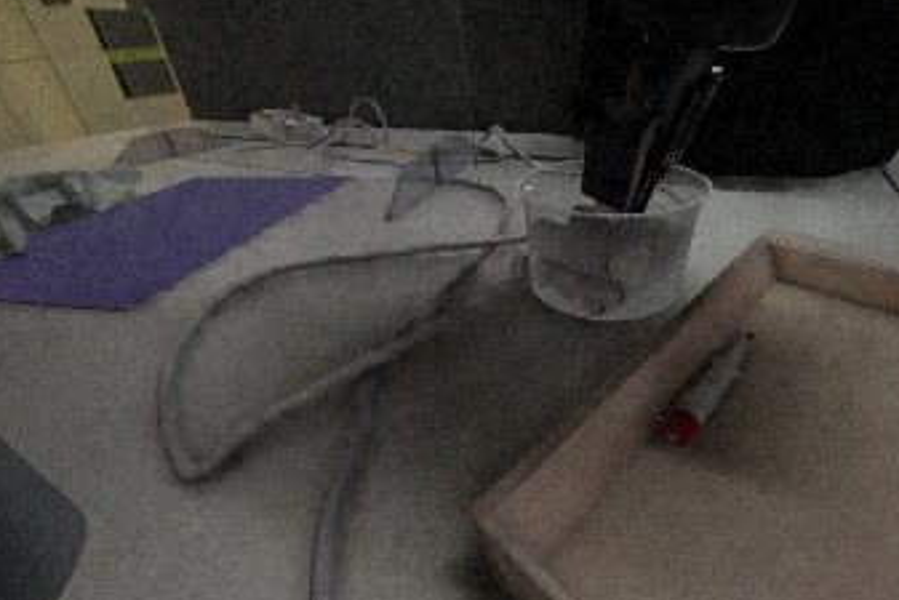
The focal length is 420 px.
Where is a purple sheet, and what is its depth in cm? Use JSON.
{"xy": [137, 268], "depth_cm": 35.8}
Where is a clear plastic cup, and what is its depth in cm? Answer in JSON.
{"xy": [574, 249], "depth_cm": 23.3}
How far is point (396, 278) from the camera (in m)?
0.321
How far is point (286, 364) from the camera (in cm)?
24.1
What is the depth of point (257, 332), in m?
0.270
